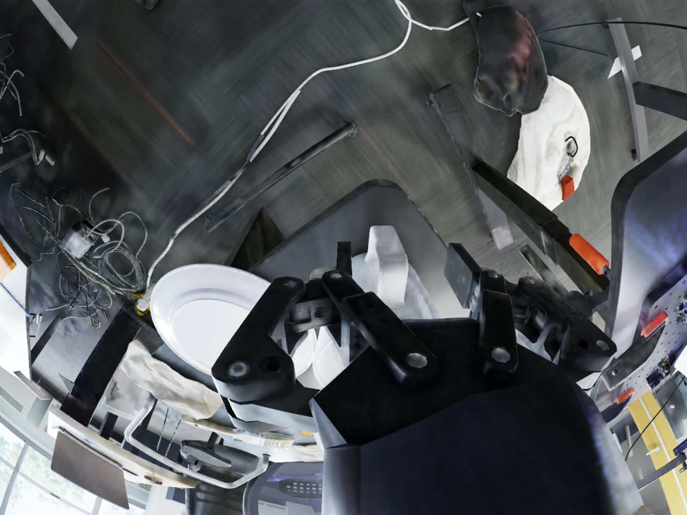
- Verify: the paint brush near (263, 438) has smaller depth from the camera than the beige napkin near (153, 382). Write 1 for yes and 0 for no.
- 0
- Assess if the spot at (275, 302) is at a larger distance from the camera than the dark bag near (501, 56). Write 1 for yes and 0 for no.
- 0
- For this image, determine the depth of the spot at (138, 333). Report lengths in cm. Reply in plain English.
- The spot at (138, 333) appears at a camera distance of 135.9 centimeters.
